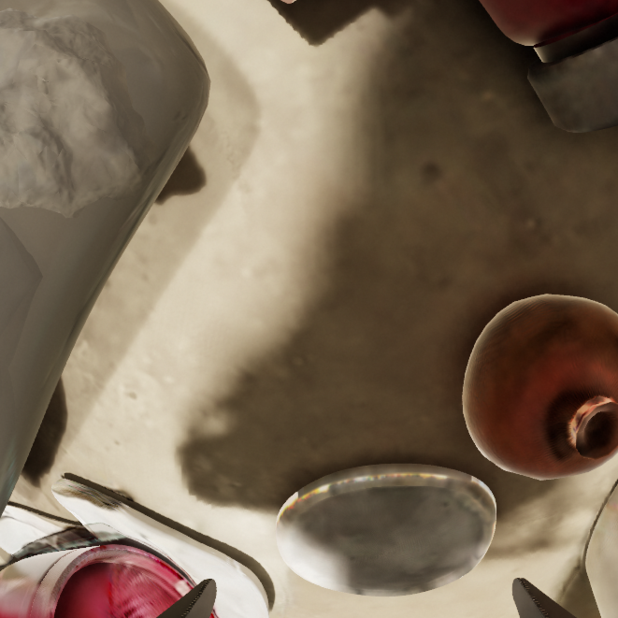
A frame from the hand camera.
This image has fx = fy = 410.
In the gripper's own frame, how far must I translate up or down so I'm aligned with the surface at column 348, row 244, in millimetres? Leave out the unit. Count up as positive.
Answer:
96
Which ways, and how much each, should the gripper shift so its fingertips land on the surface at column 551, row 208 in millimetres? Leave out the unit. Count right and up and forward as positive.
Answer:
[51, 107, 11]
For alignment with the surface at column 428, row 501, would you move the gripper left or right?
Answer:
right
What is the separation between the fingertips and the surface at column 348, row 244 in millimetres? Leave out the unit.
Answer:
97
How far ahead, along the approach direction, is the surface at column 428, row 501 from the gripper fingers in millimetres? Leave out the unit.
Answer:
34
